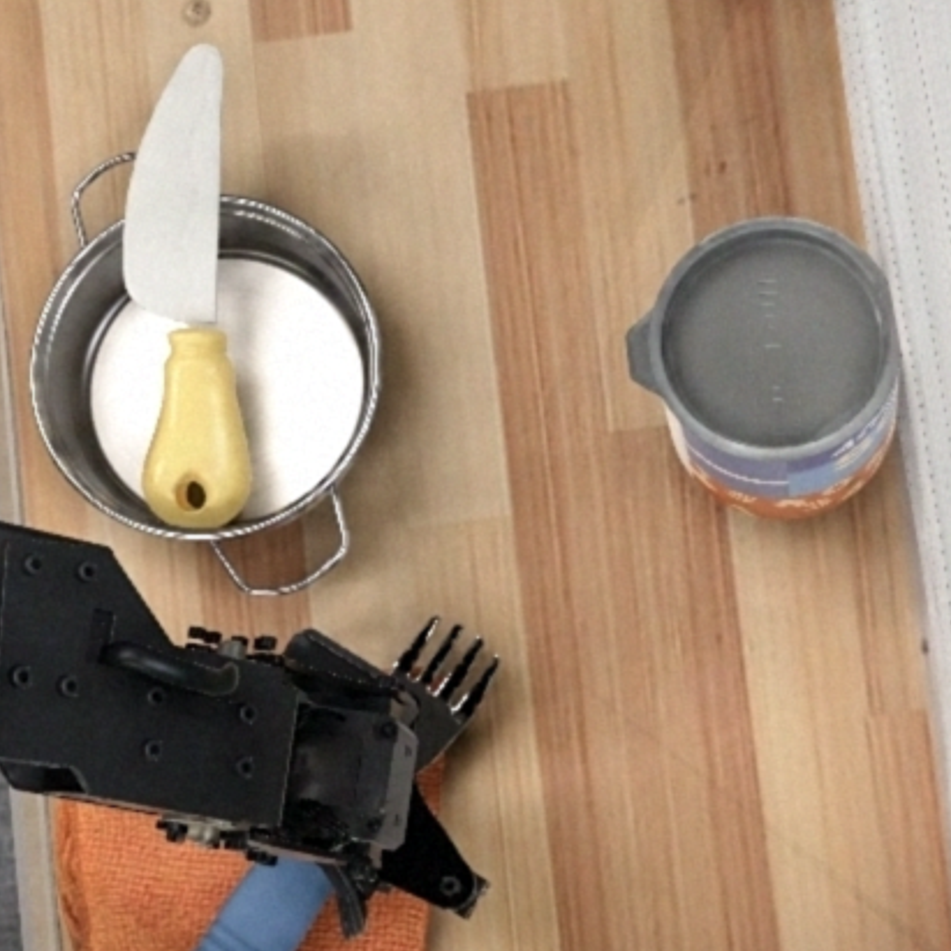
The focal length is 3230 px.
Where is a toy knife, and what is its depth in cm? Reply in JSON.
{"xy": [156, 241], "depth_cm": 88.5}
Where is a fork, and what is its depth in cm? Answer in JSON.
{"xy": [262, 926], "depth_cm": 85.9}
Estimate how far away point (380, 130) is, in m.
0.92
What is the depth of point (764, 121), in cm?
90.9
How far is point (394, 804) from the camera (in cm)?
74.3
